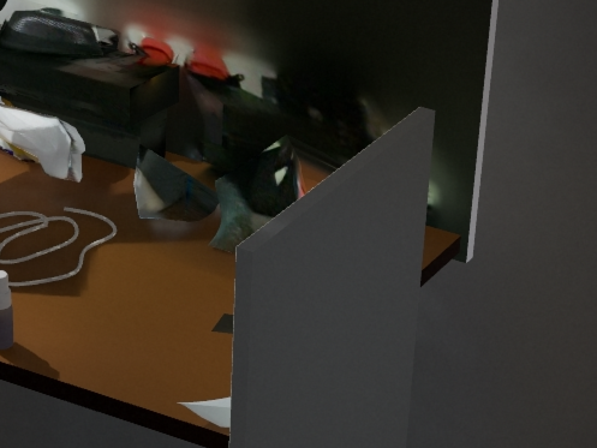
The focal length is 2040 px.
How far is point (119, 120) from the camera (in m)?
2.709
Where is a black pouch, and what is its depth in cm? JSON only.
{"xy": [25, 29], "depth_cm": 277.8}
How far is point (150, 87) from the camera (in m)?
2.712
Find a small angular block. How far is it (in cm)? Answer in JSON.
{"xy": [173, 197], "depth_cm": 265.3}
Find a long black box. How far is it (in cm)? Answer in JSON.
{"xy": [58, 83], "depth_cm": 273.4}
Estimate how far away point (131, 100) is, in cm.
268.8
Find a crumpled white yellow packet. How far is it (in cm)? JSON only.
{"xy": [65, 154], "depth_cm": 268.2}
